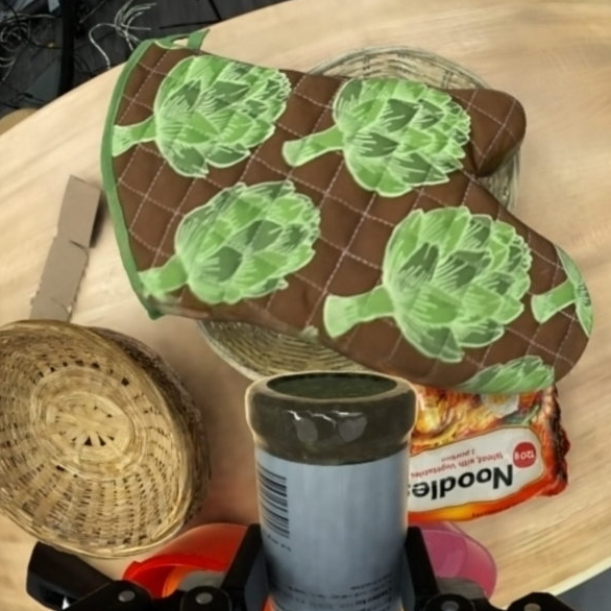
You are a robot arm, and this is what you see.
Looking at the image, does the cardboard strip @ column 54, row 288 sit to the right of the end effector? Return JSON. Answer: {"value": false}
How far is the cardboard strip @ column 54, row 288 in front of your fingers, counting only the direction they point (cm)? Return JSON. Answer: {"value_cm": 15.5}
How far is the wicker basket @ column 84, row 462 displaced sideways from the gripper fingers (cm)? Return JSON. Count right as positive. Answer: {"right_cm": -20.8}
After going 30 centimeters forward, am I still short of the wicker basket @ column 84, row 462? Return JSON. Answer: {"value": false}
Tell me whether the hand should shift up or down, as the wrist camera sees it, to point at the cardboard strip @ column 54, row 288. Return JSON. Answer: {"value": "up"}
